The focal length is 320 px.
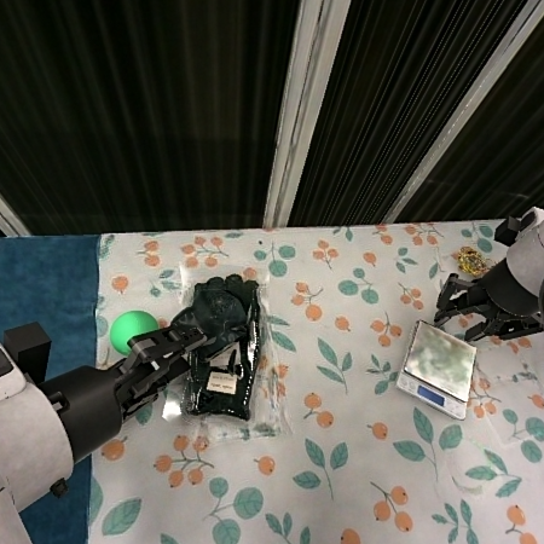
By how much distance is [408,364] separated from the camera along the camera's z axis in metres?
0.48

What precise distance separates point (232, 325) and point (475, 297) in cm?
33.7

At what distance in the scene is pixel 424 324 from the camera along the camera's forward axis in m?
0.52

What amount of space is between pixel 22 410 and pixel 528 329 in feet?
1.89

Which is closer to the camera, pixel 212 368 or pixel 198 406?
pixel 198 406

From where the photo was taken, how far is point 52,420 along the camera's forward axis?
0.23 metres

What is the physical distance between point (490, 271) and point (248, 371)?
34.5 cm

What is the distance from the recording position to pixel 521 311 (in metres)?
0.40

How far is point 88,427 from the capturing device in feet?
0.83

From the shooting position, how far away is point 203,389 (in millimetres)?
402

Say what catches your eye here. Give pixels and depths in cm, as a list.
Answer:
- silver digital scale (433, 382): 46.9 cm

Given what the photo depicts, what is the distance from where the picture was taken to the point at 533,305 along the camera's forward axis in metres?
0.38

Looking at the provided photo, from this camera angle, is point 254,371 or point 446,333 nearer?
point 254,371

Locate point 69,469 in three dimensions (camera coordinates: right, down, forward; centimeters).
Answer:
(-15.7, 15.4, 23.8)

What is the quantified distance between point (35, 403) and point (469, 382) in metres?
0.54

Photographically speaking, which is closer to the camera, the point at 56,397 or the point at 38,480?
the point at 38,480

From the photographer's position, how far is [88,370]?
0.920 ft

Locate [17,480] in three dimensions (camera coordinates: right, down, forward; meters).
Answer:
(-0.172, 0.141, 0.205)
